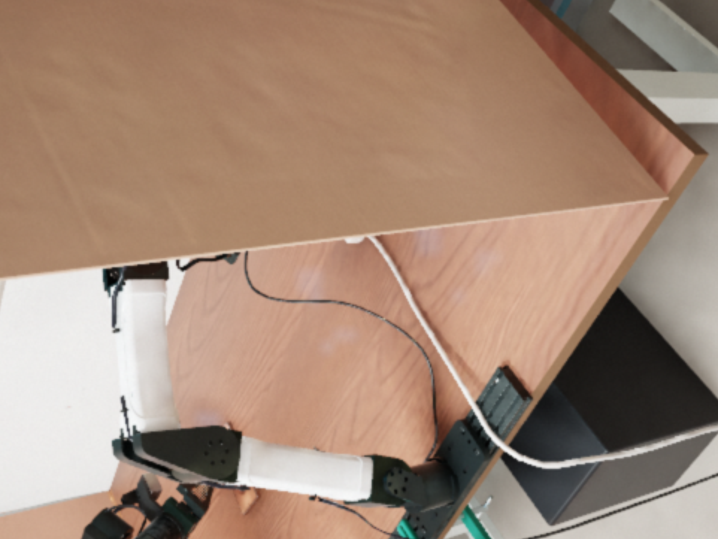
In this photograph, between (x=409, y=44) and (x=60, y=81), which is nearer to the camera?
(x=60, y=81)

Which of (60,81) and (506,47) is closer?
(60,81)

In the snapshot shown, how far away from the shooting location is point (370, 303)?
1.61 m

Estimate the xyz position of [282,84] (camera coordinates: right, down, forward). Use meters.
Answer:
(-0.074, -0.181, 1.037)

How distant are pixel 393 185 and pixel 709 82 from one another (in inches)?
41.39

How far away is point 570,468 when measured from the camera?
185.0 centimetres

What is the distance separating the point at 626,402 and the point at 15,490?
1.35 metres

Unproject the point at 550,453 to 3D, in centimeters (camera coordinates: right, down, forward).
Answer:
(34.3, 33.0, 188.8)

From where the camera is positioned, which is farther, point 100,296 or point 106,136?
point 100,296

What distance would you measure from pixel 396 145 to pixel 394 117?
0.157 ft

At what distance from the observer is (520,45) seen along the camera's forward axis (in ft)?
4.17

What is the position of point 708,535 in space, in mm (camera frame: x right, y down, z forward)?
(686, 522, 2060)

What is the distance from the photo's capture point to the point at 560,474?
1.87 meters

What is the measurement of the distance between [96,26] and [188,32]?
0.09 meters

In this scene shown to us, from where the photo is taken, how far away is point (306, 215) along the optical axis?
2.967ft

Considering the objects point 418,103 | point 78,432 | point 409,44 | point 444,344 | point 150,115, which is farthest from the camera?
point 78,432

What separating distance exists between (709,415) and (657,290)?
0.28m

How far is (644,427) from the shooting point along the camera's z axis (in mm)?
1862

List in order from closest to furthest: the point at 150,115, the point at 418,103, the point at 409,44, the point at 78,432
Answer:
the point at 150,115 → the point at 418,103 → the point at 409,44 → the point at 78,432

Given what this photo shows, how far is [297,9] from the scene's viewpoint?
45.24 inches

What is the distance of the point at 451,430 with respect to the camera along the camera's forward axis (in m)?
1.43

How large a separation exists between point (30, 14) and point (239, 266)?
3.206ft

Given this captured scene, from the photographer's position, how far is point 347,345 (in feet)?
5.49
